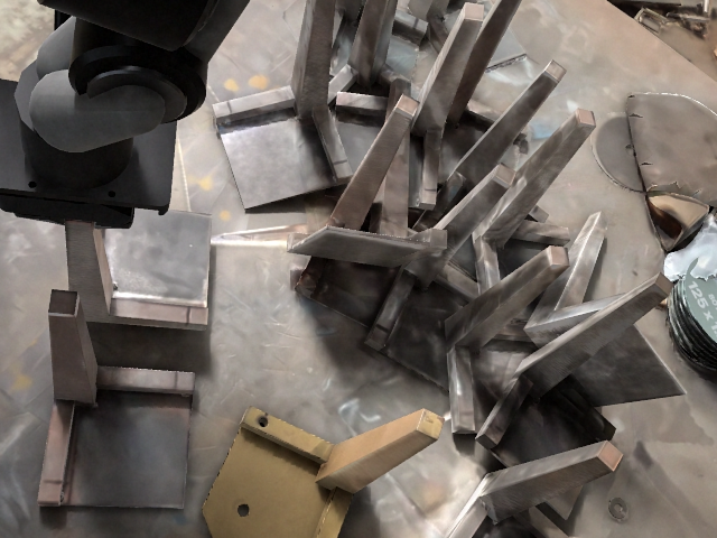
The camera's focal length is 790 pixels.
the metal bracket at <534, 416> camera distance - 0.762 metres
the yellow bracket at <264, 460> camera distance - 0.684 metres
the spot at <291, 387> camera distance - 0.721 metres
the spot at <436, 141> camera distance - 0.810 metres
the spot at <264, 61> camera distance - 0.845 metres
